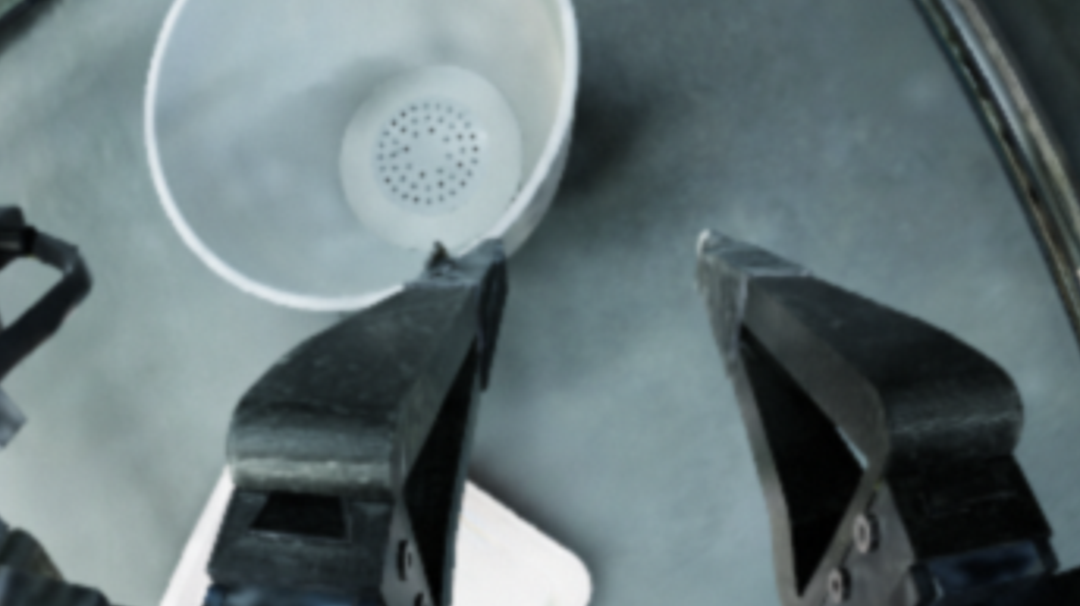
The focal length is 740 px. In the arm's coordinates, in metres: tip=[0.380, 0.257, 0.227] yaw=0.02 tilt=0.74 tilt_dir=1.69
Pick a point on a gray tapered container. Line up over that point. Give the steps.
Gray tapered container: at (315, 26)
Spot straight below the gripper: (602, 283)
Error right in the picture ≈ -0.100 m
Error up in the picture ≈ 0.091 m
Picture right, in the arm's axes = (cos(yaw), sin(yaw)) = (cos(0.02), sin(0.02)) = (1.000, 0.020)
Picture up, in the arm's axes = (-sin(yaw), cos(yaw)) = (-0.020, 1.000)
Move = error right × picture right + error up × picture up = -0.100 × (1.000, 0.020) + 0.091 × (-0.020, 1.000) = (-0.102, 0.089) m
Goal = tip + move = (0.380, 0.257) + (-0.102, 0.089) = (0.278, 0.346) m
Length of the move = √((-0.102)² + 0.089²) = 0.135 m
Lined up before the move (within 0.02 m)? 0.135 ≥ 0.02, so no
